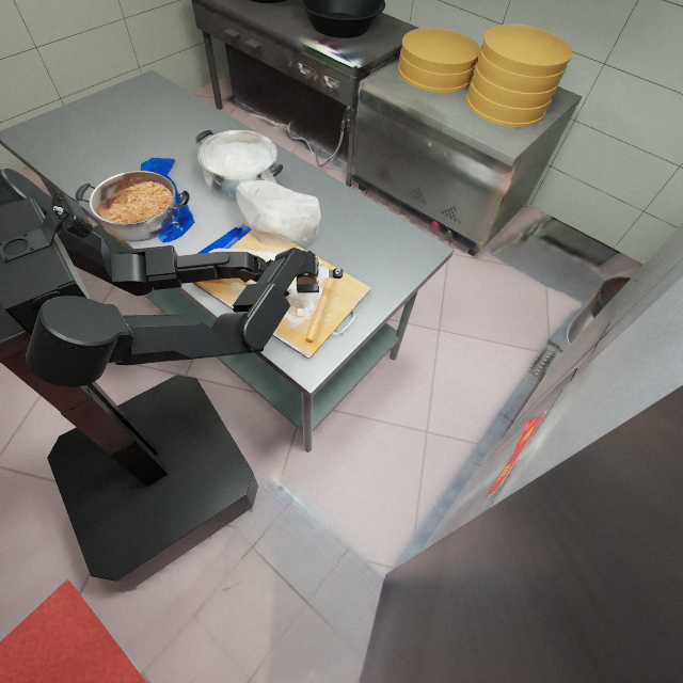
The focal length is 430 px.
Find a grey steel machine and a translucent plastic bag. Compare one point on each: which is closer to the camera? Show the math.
Grey steel machine: at (406, 160), depth ≈ 250.0 cm
Translucent plastic bag: at (294, 213), depth ≈ 140.3 cm
Depths: 140.3 < 250.0
Answer: translucent plastic bag
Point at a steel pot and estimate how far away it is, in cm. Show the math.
Pixel: (101, 190)
Opposite edges: (103, 226), (158, 173)
Size in the image = sqrt((158 - 103)^2 + (226 - 173)^2) = 76 px
Actual size ≈ 28.5 cm
Distance = focal length * actual size / size in the image = 430 * 28.5 / 76 = 161.2 cm
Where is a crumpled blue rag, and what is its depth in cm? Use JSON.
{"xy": [184, 222], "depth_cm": 157.5}
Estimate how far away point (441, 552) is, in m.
0.940
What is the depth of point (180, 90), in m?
2.085
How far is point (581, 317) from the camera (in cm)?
226.6
